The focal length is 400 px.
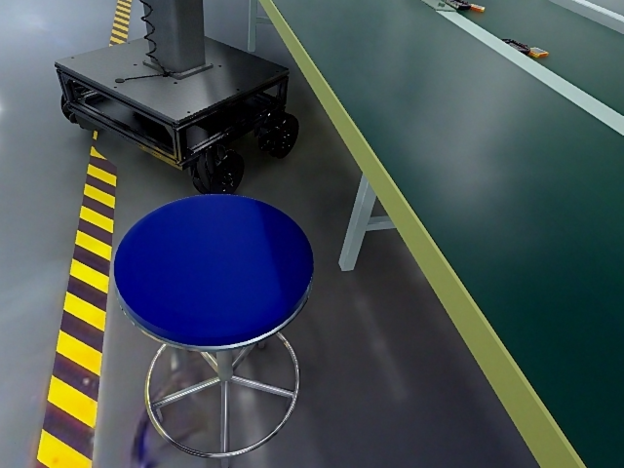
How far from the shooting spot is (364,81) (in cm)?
43.7

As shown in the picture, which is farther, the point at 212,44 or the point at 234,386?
the point at 212,44

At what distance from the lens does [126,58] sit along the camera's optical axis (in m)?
1.424

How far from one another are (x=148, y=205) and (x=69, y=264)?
31.9cm

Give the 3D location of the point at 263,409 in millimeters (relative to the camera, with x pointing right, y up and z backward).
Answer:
(-111, -403, -926)

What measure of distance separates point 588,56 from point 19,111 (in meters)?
1.954

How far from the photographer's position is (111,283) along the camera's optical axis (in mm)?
1120

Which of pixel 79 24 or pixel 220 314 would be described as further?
pixel 79 24

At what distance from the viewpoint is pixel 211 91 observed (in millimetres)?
1330

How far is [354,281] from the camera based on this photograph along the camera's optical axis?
124.8 cm

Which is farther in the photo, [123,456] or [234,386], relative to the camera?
[234,386]

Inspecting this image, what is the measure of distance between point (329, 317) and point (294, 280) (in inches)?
22.81

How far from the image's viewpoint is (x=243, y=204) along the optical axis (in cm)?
69.2

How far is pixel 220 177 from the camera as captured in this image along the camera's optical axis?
52.17 inches

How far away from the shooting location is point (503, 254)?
26.1cm

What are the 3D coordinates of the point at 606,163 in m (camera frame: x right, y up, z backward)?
(0.274, 0.066, -0.376)

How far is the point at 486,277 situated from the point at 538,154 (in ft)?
0.622
